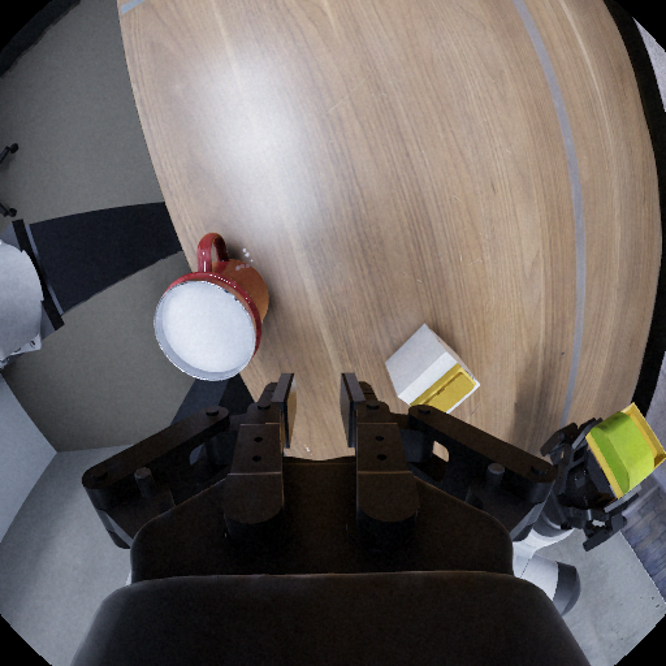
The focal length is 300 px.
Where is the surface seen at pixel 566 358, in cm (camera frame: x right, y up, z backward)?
(36.0, -3.9, -36.4)

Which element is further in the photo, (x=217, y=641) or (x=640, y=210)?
(x=640, y=210)

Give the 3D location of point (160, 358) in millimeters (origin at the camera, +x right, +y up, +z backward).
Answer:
(-845, -124, -1303)

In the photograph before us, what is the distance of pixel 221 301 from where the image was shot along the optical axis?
22.0 cm

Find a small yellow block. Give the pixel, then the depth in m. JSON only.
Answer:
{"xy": [442, 401], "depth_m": 0.275}

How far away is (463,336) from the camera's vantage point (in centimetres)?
33.7

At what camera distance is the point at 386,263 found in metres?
0.296

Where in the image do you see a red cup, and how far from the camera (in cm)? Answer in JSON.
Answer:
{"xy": [259, 293], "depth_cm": 26.4}

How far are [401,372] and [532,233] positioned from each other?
227 millimetres

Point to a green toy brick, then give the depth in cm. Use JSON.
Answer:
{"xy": [630, 453], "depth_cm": 13.0}

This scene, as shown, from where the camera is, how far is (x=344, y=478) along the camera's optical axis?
0.229 ft

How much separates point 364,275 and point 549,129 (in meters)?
0.292

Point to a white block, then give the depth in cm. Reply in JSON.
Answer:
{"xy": [422, 351], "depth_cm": 29.8}

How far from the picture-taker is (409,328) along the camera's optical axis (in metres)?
0.329

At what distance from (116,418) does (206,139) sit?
1874mm

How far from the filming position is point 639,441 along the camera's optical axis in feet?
0.431

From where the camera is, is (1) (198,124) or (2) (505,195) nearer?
(1) (198,124)

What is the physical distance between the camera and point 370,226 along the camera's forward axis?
279 mm

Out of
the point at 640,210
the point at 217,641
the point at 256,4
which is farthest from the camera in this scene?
the point at 640,210

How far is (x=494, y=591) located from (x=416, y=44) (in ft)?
1.202

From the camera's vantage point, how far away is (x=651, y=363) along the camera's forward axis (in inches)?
14.63
